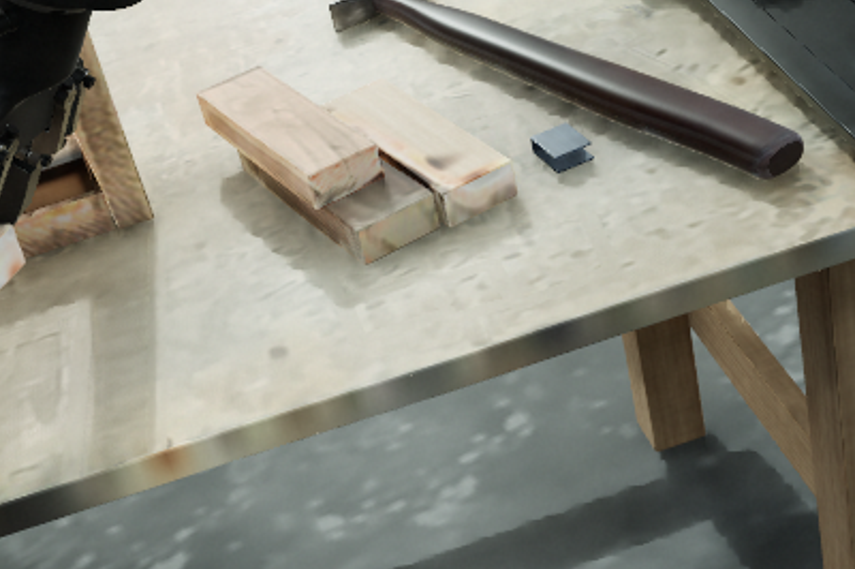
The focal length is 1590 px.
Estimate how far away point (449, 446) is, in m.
1.941
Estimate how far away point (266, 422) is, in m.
0.779
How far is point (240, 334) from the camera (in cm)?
84.4
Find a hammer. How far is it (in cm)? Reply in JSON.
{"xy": [494, 48], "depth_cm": 103.0}
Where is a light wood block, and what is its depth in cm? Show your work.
Location: (319, 159)
Opposite edges: (263, 171), (314, 103)
Apparent size = √((314 - 263)² + (171 - 103)²) = 85 px
Real size ≈ 5.2 cm
Depth = focal length · real size / apparent size = 1590 · 5.2 / 85 = 97.3 cm
